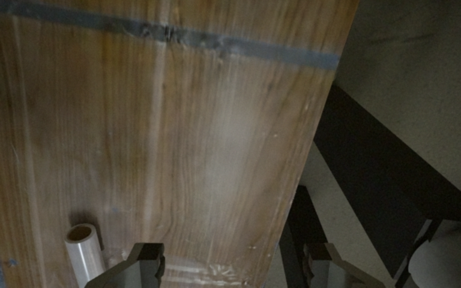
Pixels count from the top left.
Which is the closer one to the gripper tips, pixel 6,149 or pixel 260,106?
pixel 260,106

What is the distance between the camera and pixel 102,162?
17.7 inches

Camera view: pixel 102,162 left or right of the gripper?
left

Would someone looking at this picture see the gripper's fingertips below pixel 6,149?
yes

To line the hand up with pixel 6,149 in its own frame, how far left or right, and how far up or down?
left: 12.6 inches, then down: 0.9 inches

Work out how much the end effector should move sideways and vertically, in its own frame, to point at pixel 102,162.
left: 7.3 inches, then down: 1.7 inches

